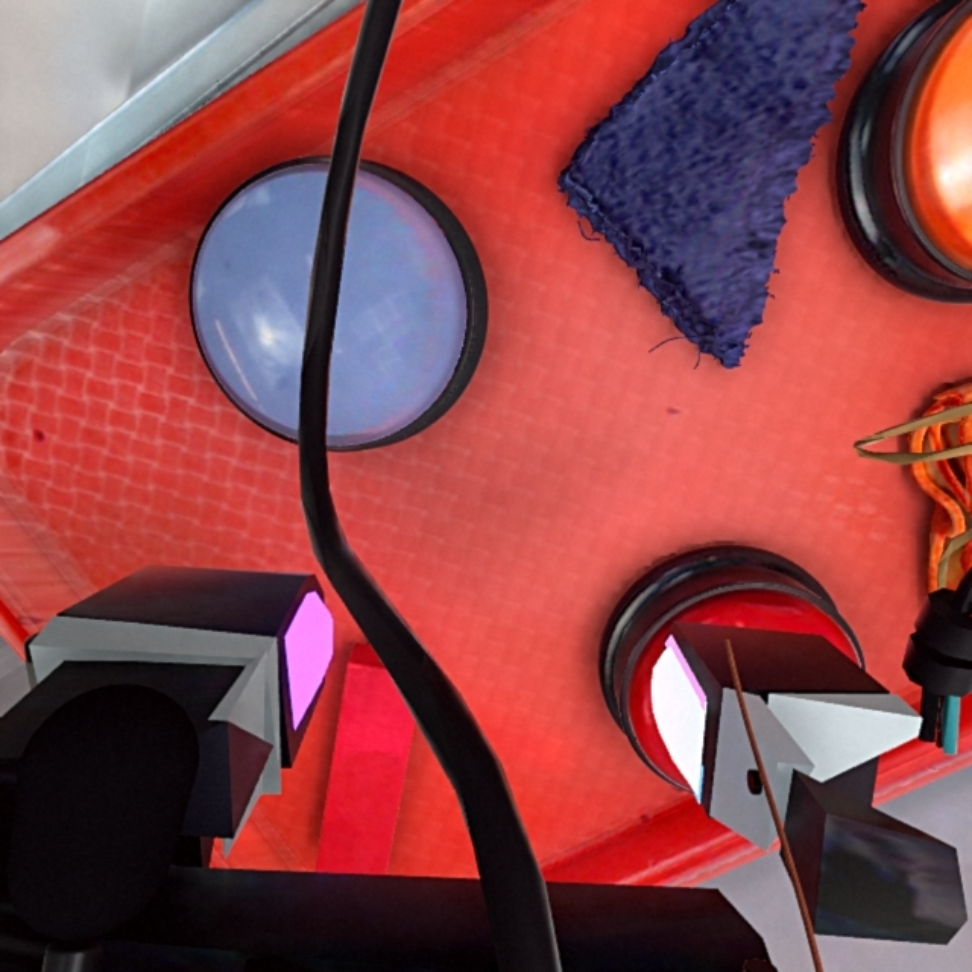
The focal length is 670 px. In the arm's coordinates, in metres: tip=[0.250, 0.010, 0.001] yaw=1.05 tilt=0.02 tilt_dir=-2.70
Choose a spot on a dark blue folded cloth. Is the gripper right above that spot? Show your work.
Dark blue folded cloth: pixel (720, 111)
Where the gripper would land: (496, 488)
Gap right in the picture ≈ 0.058 m
Gap up in the picture ≈ 0.106 m
Picture right, in the arm's axes = (cos(yaw), sin(yaw)) = (cos(1.05), sin(1.05)) = (0.498, 0.867)
Picture up, in the arm's axes = (-sin(yaw), cos(yaw)) = (-0.867, 0.498)
Move = gap right × picture right + gap up × picture up = 0.058 × (0.498, 0.867) + 0.106 × (-0.867, 0.498) = (-0.063, 0.103) m
New position = tip + move = (0.250, 0.010) + (-0.063, 0.103) = (0.187, 0.113) m
Length of the move = √((-0.063)² + 0.103²) = 0.121 m
Lined up (within 0.02 m)? 0.121 ≥ 0.02, so no
